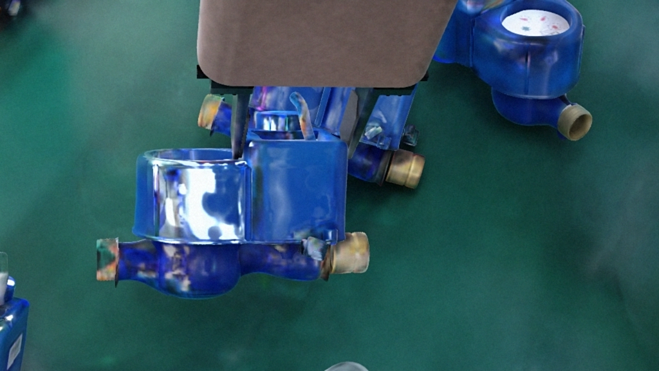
- What's the distance from my viewpoint to the point at (492,96)? Round it.
- 100 centimeters
- Between the point at (327,140) and the point at (502,105), how much farther out is the latter? Round it.
- 22 centimeters
- Could you work out the distance between the point at (192,225) and the point at (327,140)? Round it.
- 11 centimeters
- From the camera, how far is the point at (157,157)? Round it.
- 79 centimeters
- How far off is the point at (192,225) from whoever took this picture? Round it.
- 75 centimeters
- What depth does the camera see the point at (239,152) at? Round it.
- 76 centimeters
